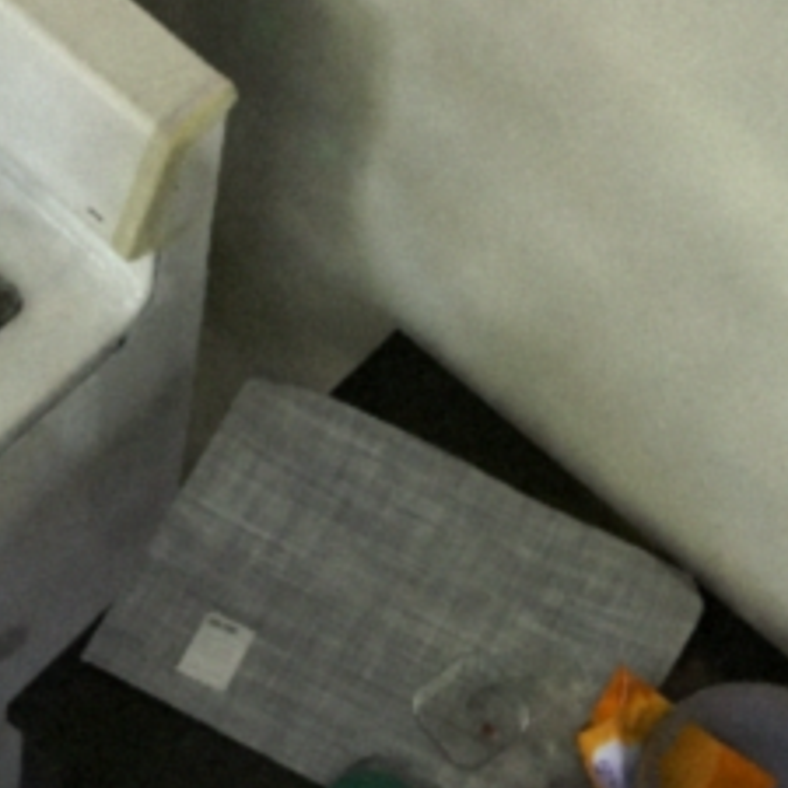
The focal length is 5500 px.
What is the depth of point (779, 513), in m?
4.598
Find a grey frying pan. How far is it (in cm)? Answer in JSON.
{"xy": [737, 719], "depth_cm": 471.0}
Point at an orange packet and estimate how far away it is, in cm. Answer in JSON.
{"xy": [621, 733], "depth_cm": 464.1}
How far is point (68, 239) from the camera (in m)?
4.669
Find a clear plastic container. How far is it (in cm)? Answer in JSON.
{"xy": [460, 688], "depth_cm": 470.9}
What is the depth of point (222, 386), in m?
5.258
